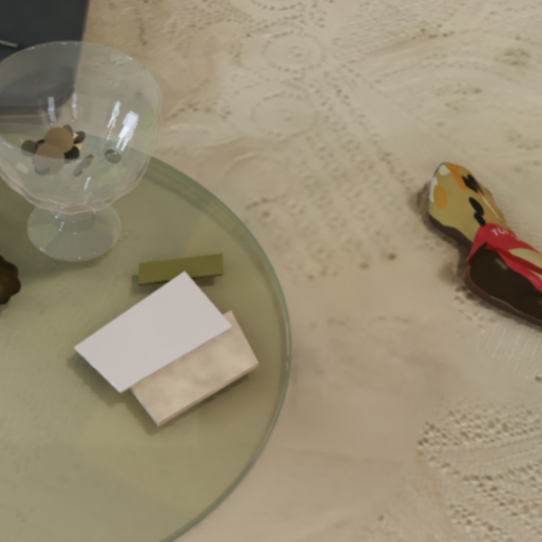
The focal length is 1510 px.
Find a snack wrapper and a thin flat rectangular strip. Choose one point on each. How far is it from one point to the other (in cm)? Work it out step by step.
Snack wrapper: pixel (473, 221), depth ≈ 88.7 cm
Thin flat rectangular strip: pixel (205, 268), depth ≈ 86.2 cm
Offset in the image plane ≈ 16.0 cm
Depth offset = 88.7 - 86.2 = 2.5 cm
Total distance = √(offset in the image plane² + depth offset²) = √(16.0² + 2.5²) = 16.2 cm
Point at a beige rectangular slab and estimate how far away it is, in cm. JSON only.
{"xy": [170, 387], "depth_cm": 80.2}
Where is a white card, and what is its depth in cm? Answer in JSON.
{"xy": [132, 350], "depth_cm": 81.5}
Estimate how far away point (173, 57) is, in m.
0.996
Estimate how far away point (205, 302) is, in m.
0.840
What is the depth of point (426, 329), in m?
0.856
